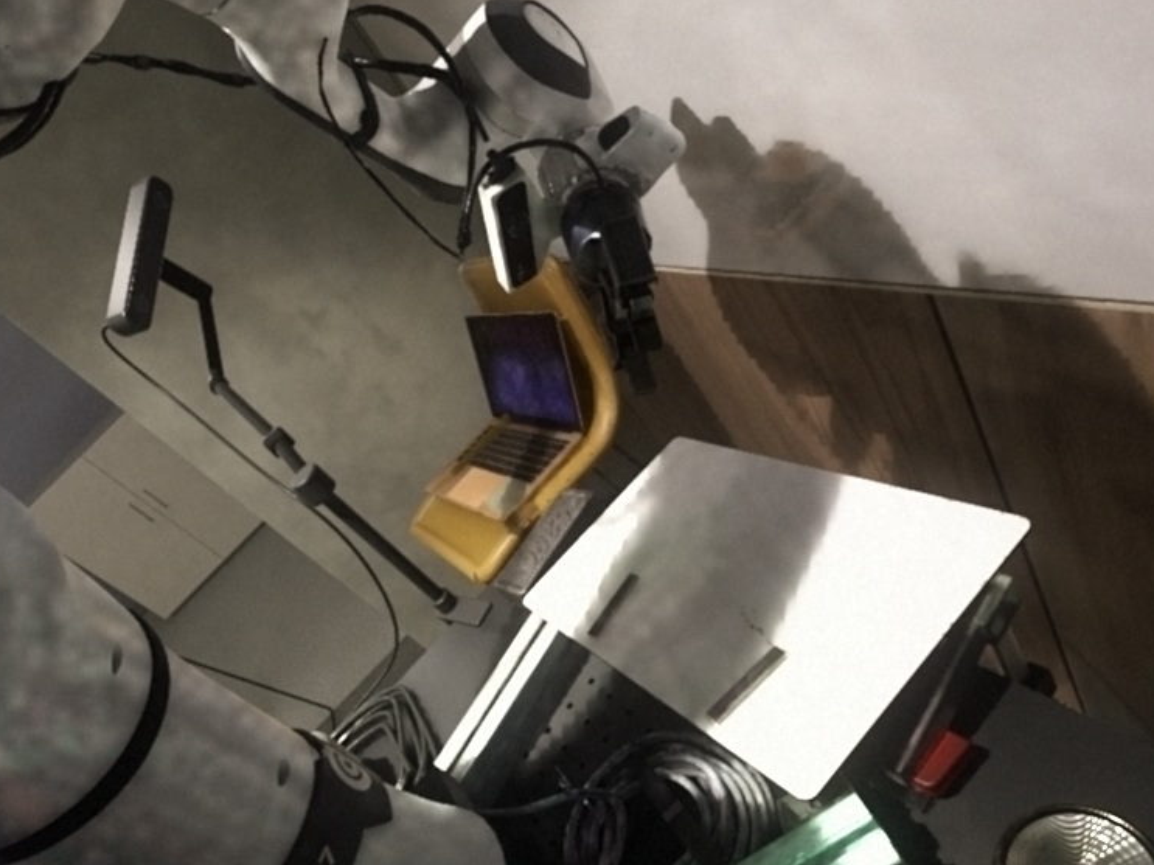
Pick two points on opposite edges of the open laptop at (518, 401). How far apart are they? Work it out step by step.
Real size ≈ 34.5 cm
Edge pixels: (491, 518), (539, 312)
Apparent size = √((539 − 491)² + (518 − 312)²) = 212 px
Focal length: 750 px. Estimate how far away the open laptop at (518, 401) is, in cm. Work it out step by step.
Depth = focal length × real size / apparent size = 750 × 34.5 / 212 = 122.1 cm
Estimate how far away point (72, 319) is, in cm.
123.9
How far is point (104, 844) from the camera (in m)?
0.298
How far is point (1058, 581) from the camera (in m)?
0.977
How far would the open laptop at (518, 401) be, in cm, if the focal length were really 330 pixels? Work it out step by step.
Depth = focal length × real size / apparent size = 330 × 34.5 / 212 = 53.7 cm
